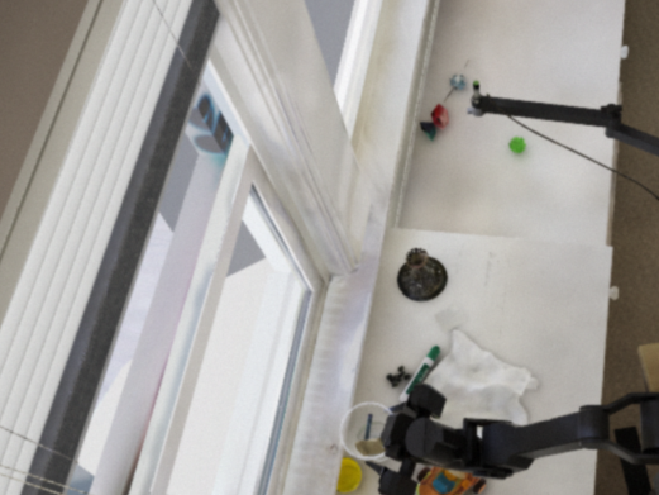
depth from camera for the point at 68,208
(Unit: feet) Digits only.
2.2
Along the viewing direction, how far away is the dark metal candle holder at 423,271, in feet? Digits only.
4.8
What is the depth value of the point at 406,250, in feet? Digits only.
5.1
Not the pixel distance, the real one: how far is the point at 326,352 from the dark metal candle holder at 423,271, in feet? Digits only.
0.8
What's the depth to the point at 458,194, in feet? Digits only.
6.0
What's the difference between how far the point at 612,305 is and how far the point at 144,223 is from the camera, in feet? Digits only.
5.7
What is the depth value of the point at 326,352, in feet? Digits only.
4.6
